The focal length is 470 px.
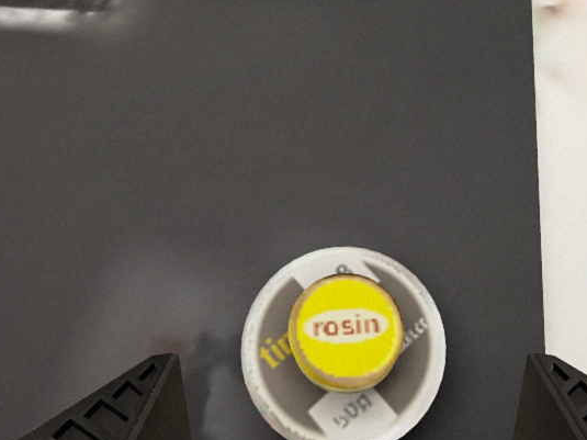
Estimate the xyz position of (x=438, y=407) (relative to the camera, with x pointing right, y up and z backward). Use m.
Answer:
(0.046, -0.060, -0.148)

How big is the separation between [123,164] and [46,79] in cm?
6.3

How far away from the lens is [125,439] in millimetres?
68

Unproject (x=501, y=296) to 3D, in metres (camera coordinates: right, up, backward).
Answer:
(0.074, -0.027, -0.162)

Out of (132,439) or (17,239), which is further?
(17,239)

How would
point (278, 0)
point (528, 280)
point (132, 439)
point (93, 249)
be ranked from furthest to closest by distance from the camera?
point (278, 0) > point (93, 249) > point (528, 280) > point (132, 439)

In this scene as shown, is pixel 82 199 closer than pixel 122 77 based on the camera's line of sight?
Yes

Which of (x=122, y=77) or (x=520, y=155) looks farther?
(x=122, y=77)

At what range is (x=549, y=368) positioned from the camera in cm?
7.5

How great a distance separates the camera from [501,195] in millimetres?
180

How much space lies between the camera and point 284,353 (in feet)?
0.430

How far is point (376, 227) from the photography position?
17.8 centimetres

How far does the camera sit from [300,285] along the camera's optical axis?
0.139 m

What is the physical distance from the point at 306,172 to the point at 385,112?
45 millimetres

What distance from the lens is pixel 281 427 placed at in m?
0.123

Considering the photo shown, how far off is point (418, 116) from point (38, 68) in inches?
6.82

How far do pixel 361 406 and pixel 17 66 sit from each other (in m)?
0.215

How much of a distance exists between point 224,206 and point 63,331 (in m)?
0.070

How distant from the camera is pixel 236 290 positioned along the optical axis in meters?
0.172

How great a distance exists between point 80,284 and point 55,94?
0.306 feet

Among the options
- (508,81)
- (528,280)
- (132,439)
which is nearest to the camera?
(132,439)

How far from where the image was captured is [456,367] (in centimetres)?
15.3

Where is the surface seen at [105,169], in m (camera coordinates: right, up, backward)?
(-0.075, 0.020, -0.200)
